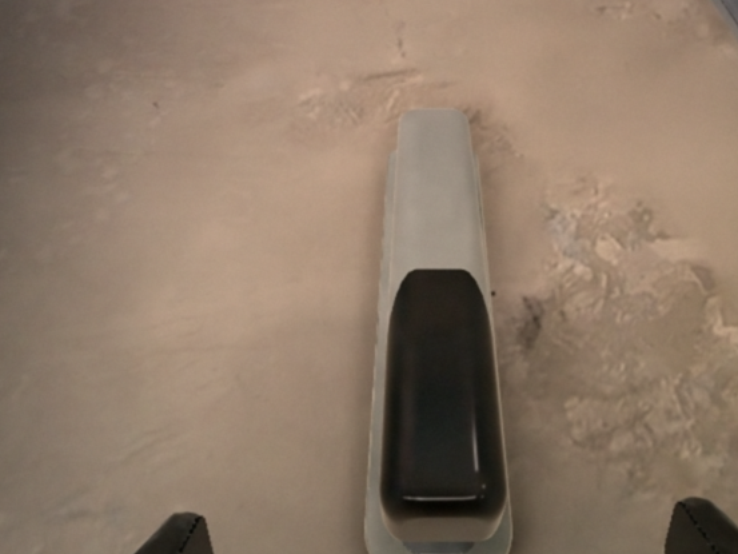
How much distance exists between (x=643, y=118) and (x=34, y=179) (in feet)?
0.82

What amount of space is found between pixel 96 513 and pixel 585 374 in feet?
0.51

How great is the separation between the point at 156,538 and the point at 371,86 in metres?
0.22

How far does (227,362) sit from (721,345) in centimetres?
16.5

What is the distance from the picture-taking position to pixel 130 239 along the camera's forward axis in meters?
0.24

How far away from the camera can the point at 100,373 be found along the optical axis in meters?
0.22

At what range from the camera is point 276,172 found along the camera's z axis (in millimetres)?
254

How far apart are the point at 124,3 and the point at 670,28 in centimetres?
26.1

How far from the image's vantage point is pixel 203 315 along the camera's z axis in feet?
0.74

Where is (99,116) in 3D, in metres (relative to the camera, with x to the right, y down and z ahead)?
(-0.112, -0.068, 0.275)

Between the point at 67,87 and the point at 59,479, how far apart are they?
17.0cm

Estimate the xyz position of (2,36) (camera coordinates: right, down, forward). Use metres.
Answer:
(-0.168, -0.112, 0.304)

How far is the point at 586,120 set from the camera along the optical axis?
257 millimetres

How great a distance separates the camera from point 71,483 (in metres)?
0.20

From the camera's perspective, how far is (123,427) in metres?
0.21

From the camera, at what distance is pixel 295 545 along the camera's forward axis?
0.19 metres

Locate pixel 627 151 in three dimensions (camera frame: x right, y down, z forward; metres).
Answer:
(0.106, -0.051, 0.248)

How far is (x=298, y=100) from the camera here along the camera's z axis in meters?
0.27
